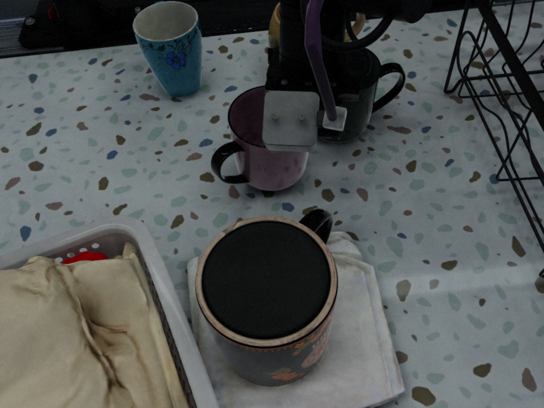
[INFO] the dark patterned cup @ column 265, row 298 depth value: 32.2 centimetres.
[INFO] the spot at column 542, row 282 distance to camera: 46.9 centimetres.
[INFO] the black wire dish rack @ column 490, row 18 distance from lens: 46.7 centimetres.
[INFO] the blue cup @ column 161, row 37 observed depth: 62.5 centimetres.
[INFO] foreground pick, the spot at column 465, row 58 vs the spot at column 75, row 221: The spot at column 75, row 221.
[INFO] farther target (the spot at column 371, row 389, the spot at column 149, row 202): The spot at column 149, row 202.
[INFO] Euclidean the black wire dish rack @ column 490, row 18–the dark patterned cup @ column 265, row 298: 37.0 centimetres.
